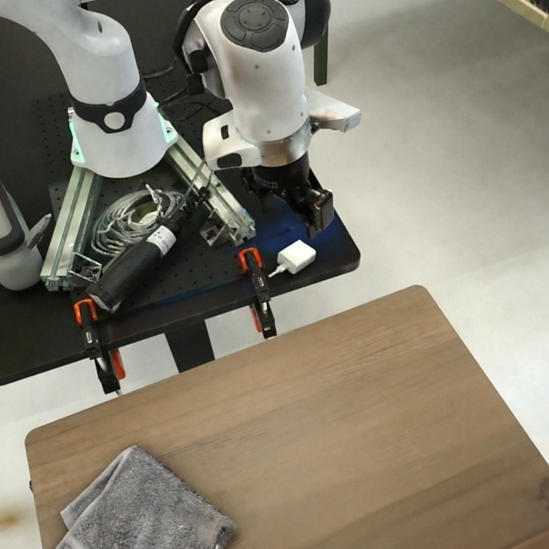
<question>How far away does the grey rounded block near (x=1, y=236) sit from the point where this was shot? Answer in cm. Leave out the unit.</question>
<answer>94.4</answer>
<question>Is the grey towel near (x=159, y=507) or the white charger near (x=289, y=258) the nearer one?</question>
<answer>grey towel</answer>
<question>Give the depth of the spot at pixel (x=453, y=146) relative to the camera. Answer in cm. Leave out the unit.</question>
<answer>218.4</answer>
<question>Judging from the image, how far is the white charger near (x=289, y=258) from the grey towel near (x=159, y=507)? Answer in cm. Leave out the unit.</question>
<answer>40.6</answer>
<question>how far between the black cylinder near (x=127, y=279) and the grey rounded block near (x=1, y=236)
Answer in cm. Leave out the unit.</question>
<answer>20.6</answer>
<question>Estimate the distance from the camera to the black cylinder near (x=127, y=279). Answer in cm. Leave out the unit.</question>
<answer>92.7</answer>
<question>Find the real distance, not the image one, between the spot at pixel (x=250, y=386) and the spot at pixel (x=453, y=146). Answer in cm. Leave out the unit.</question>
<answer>158.8</answer>
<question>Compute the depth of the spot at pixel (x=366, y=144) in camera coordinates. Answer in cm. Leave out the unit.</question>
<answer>221.1</answer>
